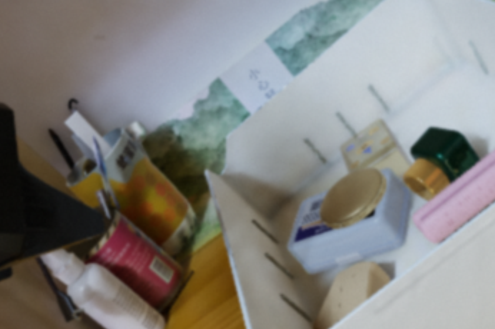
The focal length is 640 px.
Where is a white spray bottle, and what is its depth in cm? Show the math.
Location: (129, 325)
Edge pixels: (101, 326), (131, 288)
Size in pixels = √((131 - 101)² + (326 - 288)²) = 48 px
Actual size ≈ 4.4 cm
Distance from the camera = focal length · actual size / size in pixels = 640 · 4.4 / 48 = 58.7 cm
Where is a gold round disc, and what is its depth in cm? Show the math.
Location: (338, 208)
Edge pixels: (326, 224), (380, 170)
Size in pixels = √((380 - 326)² + (224 - 170)²) = 76 px
Actual size ≈ 5.6 cm
Distance from the camera = focal length · actual size / size in pixels = 640 · 5.6 / 76 = 47.2 cm
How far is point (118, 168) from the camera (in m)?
0.656
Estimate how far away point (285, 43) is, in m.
0.702
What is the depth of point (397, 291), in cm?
31.9
